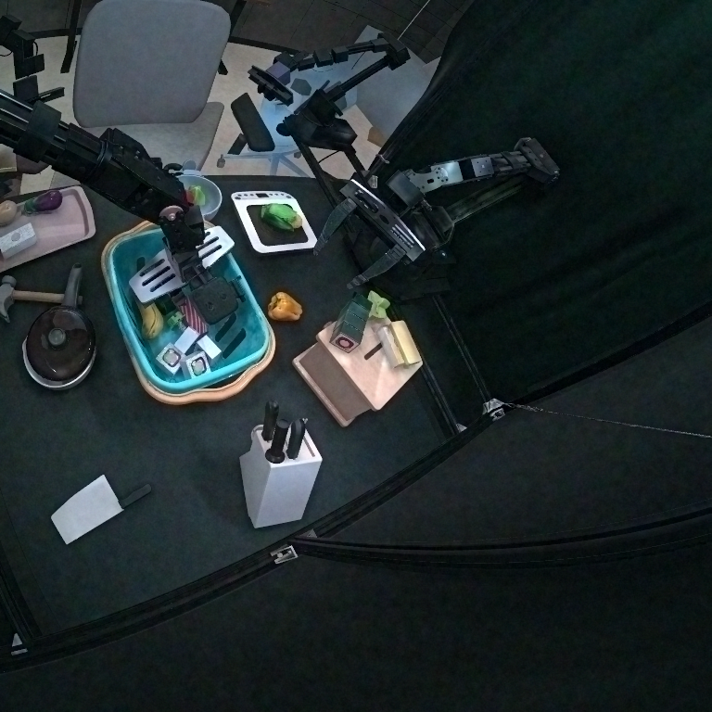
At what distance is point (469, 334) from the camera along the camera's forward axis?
88.0 centimetres

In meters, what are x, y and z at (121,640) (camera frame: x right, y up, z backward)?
(-0.286, -0.347, -0.273)

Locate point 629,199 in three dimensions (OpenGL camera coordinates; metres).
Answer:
(0.522, 0.299, -0.502)

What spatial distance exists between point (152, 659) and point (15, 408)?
1.248 ft

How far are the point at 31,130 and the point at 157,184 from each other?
0.461 ft

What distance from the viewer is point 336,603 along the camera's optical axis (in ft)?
0.861

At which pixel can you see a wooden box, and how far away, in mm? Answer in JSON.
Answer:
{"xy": [339, 381], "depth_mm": 573}

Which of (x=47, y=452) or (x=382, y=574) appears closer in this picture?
(x=382, y=574)

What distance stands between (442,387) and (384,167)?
0.640m

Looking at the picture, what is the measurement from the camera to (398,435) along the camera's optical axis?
2.235 ft

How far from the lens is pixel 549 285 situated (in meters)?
0.684

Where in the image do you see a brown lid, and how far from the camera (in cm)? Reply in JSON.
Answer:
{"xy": [50, 344], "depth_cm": 37.0}

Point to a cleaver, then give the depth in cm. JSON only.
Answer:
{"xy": [76, 524], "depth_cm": 33.6}

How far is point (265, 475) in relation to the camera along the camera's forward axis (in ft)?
1.335

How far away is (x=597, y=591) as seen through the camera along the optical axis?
0.419 ft

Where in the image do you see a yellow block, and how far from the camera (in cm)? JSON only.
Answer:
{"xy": [408, 344], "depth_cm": 58.7}

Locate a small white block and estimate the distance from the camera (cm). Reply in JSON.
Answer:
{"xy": [27, 234], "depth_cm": 40.5}

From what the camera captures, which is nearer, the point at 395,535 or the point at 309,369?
the point at 395,535

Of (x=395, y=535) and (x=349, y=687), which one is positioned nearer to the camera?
(x=349, y=687)

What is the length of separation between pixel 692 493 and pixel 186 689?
0.372 meters

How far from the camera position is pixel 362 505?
55.5 centimetres

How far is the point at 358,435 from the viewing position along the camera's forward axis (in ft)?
2.082
